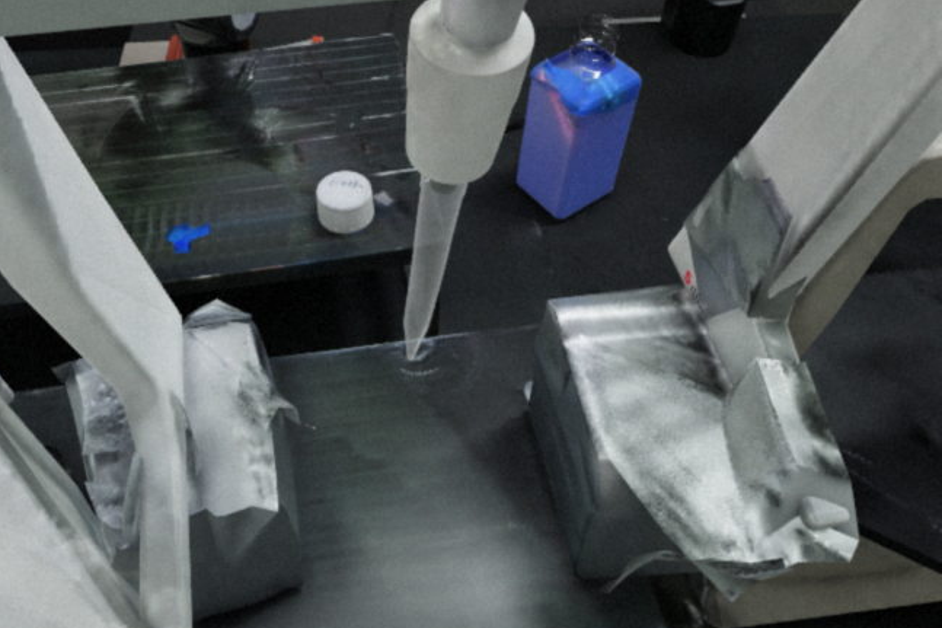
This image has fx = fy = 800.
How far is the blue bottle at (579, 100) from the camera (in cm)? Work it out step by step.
Physical span ~ 18.5 cm
Endpoints: (549, 212), (603, 14)
Span in pixels = sqrt((603 - 549)**2 + (212 - 14)**2) = 205 px
Distance from the camera = focal length * physical span / span in pixels = 800 * 18.5 / 205 = 72.2 cm
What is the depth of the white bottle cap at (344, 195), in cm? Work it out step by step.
Physical span ~ 4.5 cm
Endpoints: (342, 170), (347, 232)
Span in pixels = sqrt((347 - 342)**2 + (232 - 170)**2) = 62 px
Distance from the camera = focal length * physical span / span in pixels = 800 * 4.5 / 62 = 58.1 cm
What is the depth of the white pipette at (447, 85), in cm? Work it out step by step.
Physical span ~ 3.5 cm
Endpoints: (406, 85), (521, 85)
Span in pixels = 521 - 406 = 115 px
Distance from the camera = focal length * physical span / span in pixels = 800 * 3.5 / 115 = 24.3 cm
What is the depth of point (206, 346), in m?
0.39
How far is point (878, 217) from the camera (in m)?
0.30
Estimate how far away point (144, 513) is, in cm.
31.3
